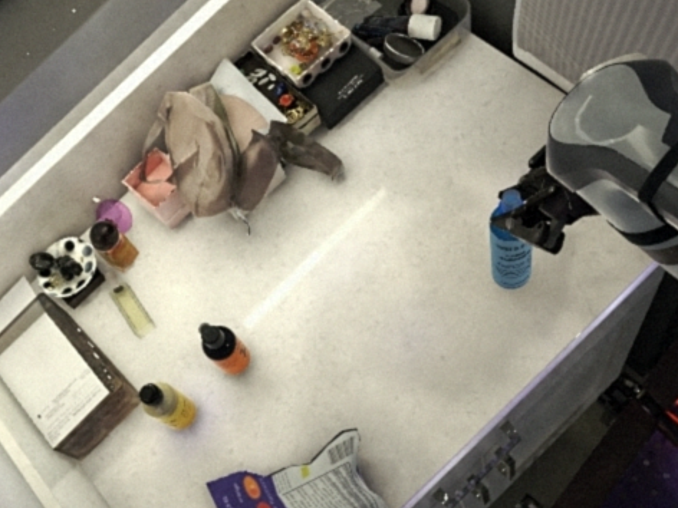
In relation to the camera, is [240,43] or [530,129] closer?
[530,129]

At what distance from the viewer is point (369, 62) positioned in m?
1.167

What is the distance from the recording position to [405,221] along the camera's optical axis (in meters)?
1.086

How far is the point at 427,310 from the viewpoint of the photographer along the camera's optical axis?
1.027 metres

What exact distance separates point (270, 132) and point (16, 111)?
517 mm

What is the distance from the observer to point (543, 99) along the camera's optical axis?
3.678 feet

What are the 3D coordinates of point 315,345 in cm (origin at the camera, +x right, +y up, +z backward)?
(-3.2, -12.1, -103.7)

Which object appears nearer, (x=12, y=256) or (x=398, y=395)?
(x=398, y=395)

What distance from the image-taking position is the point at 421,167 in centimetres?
111.6

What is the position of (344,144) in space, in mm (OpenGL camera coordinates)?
(6, 158, -1158)

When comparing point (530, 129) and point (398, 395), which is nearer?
point (398, 395)

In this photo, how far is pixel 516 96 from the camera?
1132 millimetres

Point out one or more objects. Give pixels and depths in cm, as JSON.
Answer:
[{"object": "crumpled taupe cloth", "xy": [210, 167], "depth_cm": 99.7}, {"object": "white printed paper", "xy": [26, 372], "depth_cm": 102.8}, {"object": "dark box", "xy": [28, 314], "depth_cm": 106.6}, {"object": "clear bin", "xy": [434, 59], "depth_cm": 115.9}]

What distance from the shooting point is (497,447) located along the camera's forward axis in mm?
1210

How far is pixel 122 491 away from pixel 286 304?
1.096ft

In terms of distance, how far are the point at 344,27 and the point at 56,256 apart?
0.541 m

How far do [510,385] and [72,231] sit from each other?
673 millimetres

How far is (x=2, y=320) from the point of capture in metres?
1.098
